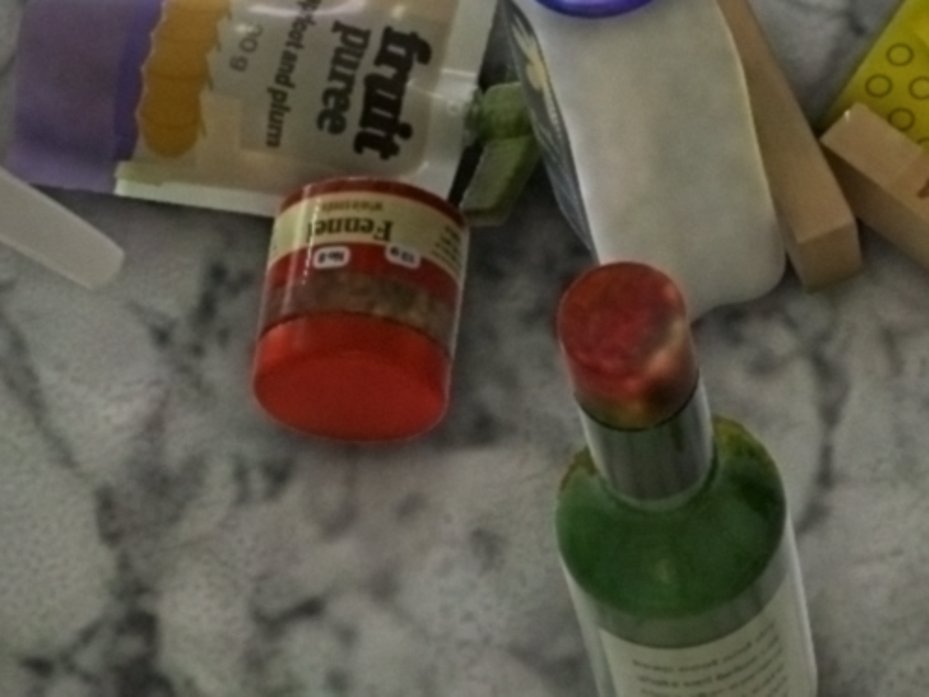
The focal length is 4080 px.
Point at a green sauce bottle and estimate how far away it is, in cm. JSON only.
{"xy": [662, 617], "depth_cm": 83.7}
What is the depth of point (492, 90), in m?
1.00
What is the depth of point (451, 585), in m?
0.95
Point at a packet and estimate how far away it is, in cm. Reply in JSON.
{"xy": [150, 113], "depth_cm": 99.0}
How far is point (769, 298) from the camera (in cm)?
98.2
